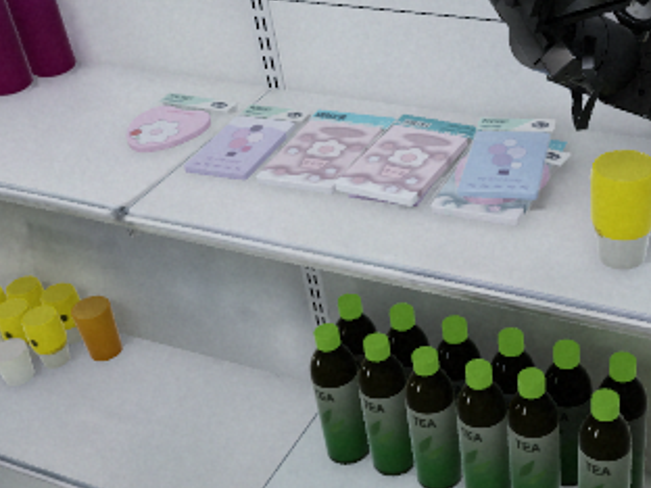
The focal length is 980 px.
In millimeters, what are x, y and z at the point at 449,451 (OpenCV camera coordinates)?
(160, 266, 1244)

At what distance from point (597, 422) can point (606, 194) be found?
409 mm

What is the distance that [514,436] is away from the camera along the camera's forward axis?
1155mm

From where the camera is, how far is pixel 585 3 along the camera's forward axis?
2.026 feet

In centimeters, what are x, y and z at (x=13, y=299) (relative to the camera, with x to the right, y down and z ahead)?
(-49.2, 8.8, 163.9)

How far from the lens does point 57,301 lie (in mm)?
1617

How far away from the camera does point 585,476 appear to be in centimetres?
112.5

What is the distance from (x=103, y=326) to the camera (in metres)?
1.58

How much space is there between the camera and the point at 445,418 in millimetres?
1209

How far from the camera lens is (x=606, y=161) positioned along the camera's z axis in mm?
780

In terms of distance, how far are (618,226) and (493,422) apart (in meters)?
0.45

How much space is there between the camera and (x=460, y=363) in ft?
4.03
